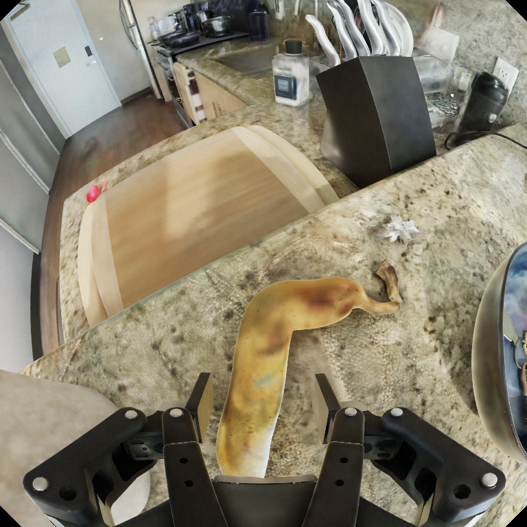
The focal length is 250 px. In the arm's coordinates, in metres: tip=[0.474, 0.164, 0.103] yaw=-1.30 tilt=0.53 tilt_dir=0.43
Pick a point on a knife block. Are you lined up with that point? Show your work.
Knife block: at (392, 116)
Going straight down, the gripper lands at: (263, 386)
Offset right in the image: about 0.175 m
Offset up in the image: about 0.303 m
Image right, in the arm's axes = (cos(yaw), sin(yaw)) = (cos(-1.30), sin(-1.30)) = (0.267, -0.964)
Image up, in the arm's axes = (-sin(yaw), cos(yaw)) = (0.964, 0.267)
Move = offset right * image right + offset up * image up = 0.175 * (0.267, -0.964) + 0.303 * (0.964, 0.267) = (0.339, -0.088) m
Target = tip + move = (0.474, 0.164) + (0.339, -0.088) = (0.813, 0.076) m
Distance to move = sqrt(0.339^2 + (-0.088)^2) = 0.350 m
Lined up (within 0.02 m)? 0.350 >= 0.02, so no
